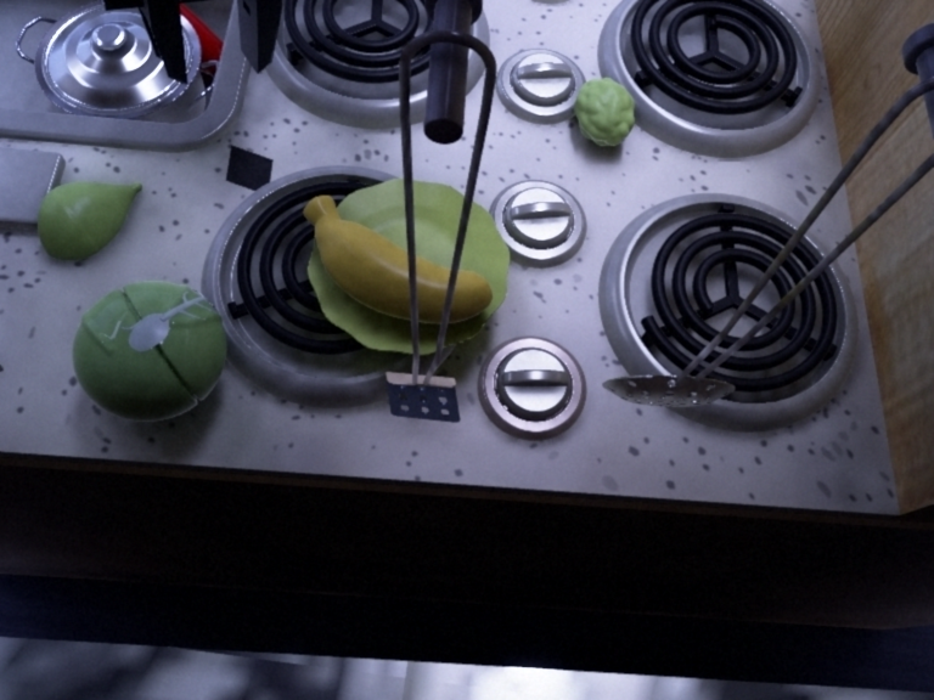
distance between the silver pot located at <190, 105> and the green cabbage located at <156, 326>:
7.7 inches
the slotted kitchen utensil located at <405, 80>-the silver pot located at <190, 105> closer to camera:
The slotted kitchen utensil
breadth of the green cabbage:
2.5 inches
